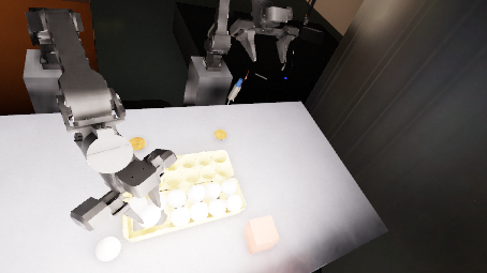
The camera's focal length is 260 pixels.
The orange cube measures 8 centimetres across.
